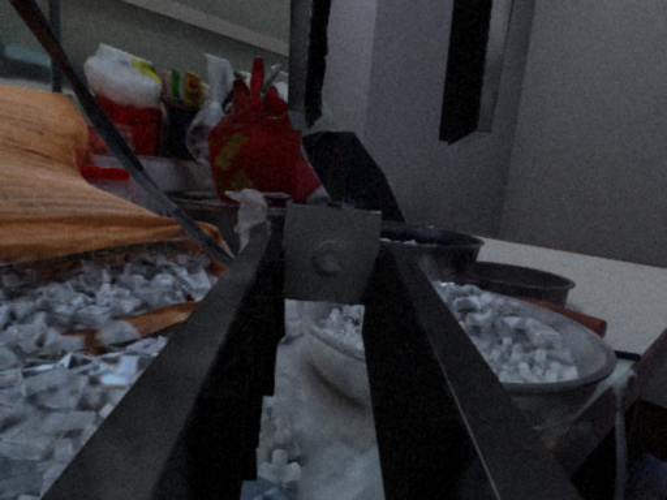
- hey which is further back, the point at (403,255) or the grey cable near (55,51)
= grey cable near (55,51)
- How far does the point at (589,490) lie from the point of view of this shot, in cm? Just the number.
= 113.9
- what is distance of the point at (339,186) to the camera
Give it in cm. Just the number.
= 109.0
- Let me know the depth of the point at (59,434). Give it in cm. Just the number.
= 20.5
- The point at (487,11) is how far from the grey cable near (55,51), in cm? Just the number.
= 23.8
